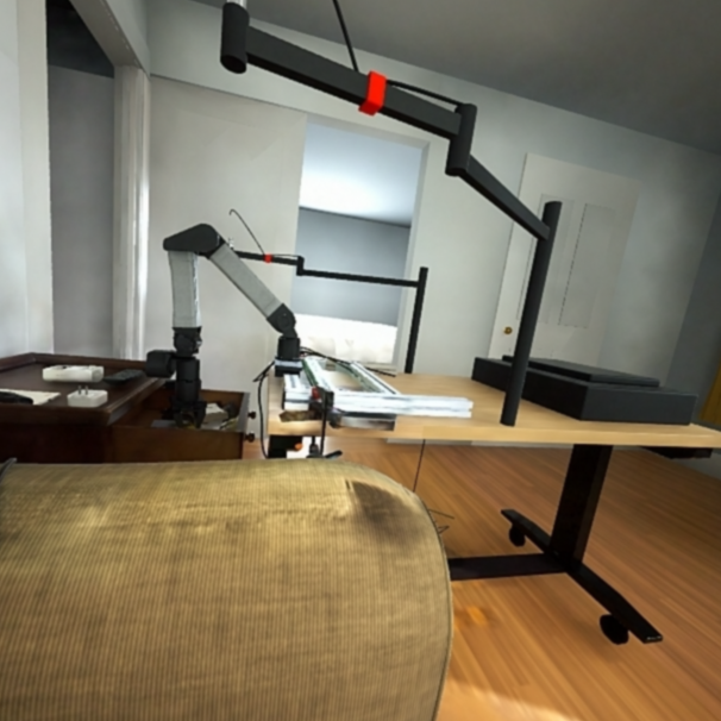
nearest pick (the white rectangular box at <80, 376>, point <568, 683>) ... white rectangular box at <80, 376>
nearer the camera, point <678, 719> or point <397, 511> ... point <397, 511>
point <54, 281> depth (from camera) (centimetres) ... 182
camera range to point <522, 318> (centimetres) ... 72
